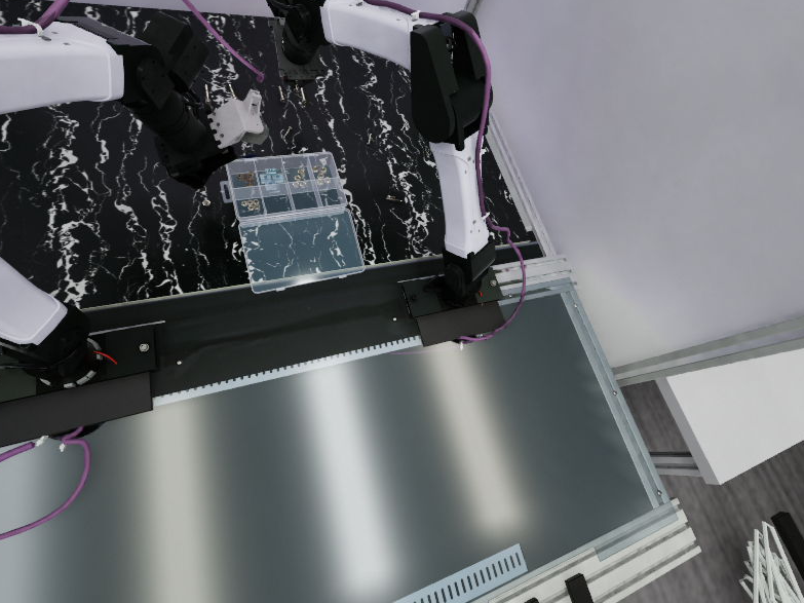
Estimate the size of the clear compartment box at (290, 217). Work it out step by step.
True size ≈ 21.1 cm
Opposite edges: (239, 231), (347, 202)
Size in the image = √((347 − 239)² + (231 − 202)²) = 112 px
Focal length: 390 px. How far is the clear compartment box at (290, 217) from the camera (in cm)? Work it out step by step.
Distance = focal length × true size / size in the image = 390 × 21.1 / 112 = 73.5 cm
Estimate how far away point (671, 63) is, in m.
0.64
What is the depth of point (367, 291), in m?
0.73
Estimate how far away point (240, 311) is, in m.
0.66
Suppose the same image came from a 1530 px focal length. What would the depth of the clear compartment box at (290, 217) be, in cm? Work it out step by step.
Distance = focal length × true size / size in the image = 1530 × 21.1 / 112 = 288.2 cm
